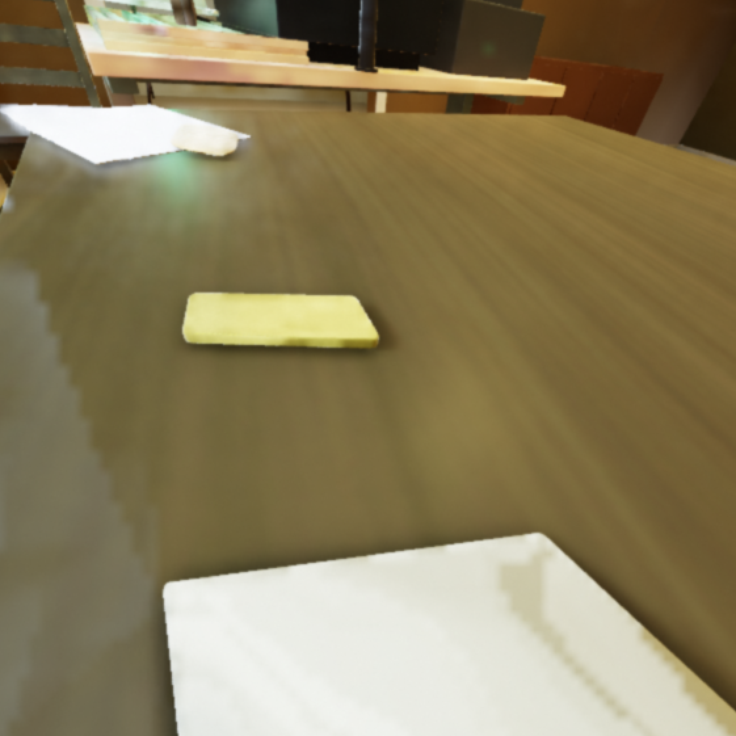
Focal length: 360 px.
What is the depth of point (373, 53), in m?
0.765
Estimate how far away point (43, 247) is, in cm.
21.2
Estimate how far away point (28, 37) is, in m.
1.294
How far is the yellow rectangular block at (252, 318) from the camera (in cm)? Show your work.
True size: about 8.7 cm
Endpoints: (184, 316), (371, 322)
Apparent size = sqrt((371 - 184)^2 + (322 - 316)^2) = 187 px
Depth = focal length * true size / apparent size = 360 * 8.7 / 187 = 16.7 cm
